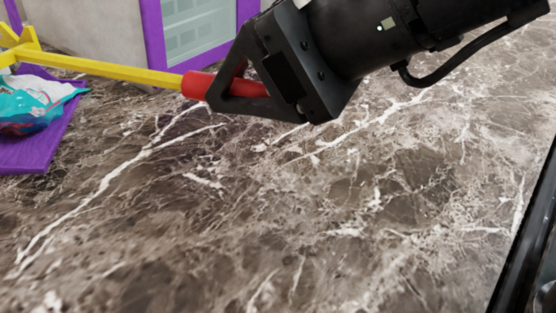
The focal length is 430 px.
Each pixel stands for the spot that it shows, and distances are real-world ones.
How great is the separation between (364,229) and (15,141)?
1.089 feet

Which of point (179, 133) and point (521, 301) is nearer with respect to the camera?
point (521, 301)

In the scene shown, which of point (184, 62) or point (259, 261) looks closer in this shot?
point (259, 261)

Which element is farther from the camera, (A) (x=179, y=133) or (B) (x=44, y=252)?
(A) (x=179, y=133)

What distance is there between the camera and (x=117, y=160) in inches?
15.61

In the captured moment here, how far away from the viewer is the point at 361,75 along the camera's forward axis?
24.3 centimetres

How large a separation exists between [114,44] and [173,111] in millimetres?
109

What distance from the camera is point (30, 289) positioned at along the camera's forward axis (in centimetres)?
28.5

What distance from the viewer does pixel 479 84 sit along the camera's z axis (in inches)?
22.15

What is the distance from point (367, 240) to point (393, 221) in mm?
34

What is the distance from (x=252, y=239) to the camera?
33.1 centimetres

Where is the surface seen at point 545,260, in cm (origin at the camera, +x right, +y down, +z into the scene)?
(18.5, 7.2, 29.5)

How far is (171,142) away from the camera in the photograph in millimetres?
423

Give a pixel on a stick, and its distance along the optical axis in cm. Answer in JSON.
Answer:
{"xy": [26, 46], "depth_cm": 38.4}

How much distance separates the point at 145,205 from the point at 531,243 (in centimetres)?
31.3

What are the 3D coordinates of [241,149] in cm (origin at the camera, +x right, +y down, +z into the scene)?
(-3.6, -0.7, 42.1)

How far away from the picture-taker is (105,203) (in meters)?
0.352

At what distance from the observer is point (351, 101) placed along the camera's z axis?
506 millimetres
